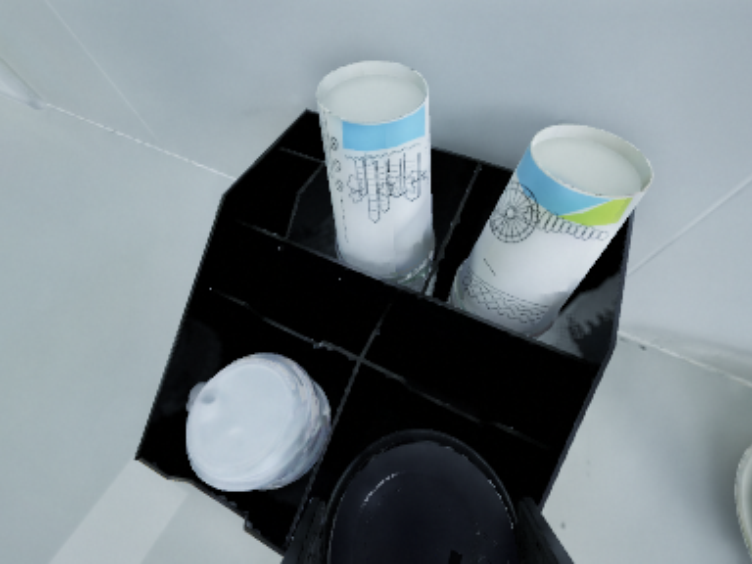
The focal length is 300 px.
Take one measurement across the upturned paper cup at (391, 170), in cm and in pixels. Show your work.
Physical span ≈ 6.1 cm
Opposite edges: (327, 173), (430, 169)
Span in pixels = √((430 − 327)² + (173 − 169)²) = 103 px
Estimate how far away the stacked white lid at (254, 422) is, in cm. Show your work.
Physical span ≈ 8.2 cm
Opposite edges: (188, 422), (313, 422)
Span in pixels = 313 − 188 = 125 px
Depth = focal length × physical span / span in pixels = 300 × 8.2 / 125 = 19.7 cm
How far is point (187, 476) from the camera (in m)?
0.23
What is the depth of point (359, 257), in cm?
22.5
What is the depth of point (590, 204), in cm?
13.4
